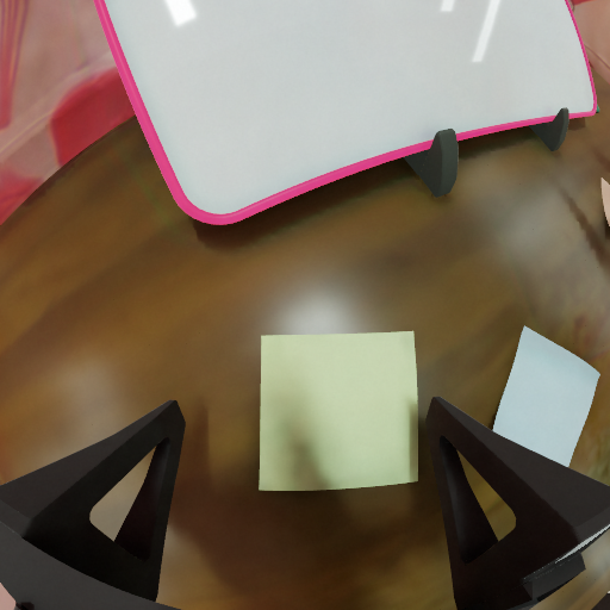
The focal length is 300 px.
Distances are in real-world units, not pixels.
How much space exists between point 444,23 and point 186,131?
16.9 cm

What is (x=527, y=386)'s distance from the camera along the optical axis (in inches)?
5.01

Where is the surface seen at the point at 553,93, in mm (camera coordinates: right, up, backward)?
(212, 181, -145)

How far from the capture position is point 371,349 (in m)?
0.141

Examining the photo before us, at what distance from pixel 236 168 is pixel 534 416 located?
200 millimetres

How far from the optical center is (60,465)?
0.050 metres

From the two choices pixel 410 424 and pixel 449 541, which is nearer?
pixel 449 541

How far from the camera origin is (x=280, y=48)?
0.344ft

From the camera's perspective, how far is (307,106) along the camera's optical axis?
0.121 m

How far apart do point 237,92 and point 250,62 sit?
17 millimetres

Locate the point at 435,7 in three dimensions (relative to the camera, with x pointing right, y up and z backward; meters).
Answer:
(0.080, 0.182, -0.104)

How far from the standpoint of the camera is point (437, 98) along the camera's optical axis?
132mm

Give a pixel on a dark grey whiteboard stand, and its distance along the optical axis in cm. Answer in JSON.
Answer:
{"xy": [444, 147], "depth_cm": 13.1}

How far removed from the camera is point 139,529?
7.1 centimetres

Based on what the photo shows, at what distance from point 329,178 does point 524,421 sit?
164mm

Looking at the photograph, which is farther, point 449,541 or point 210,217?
point 210,217

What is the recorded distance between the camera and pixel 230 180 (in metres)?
0.128

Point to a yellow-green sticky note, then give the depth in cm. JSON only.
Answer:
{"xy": [346, 410], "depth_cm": 13.4}

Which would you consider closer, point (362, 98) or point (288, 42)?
point (288, 42)
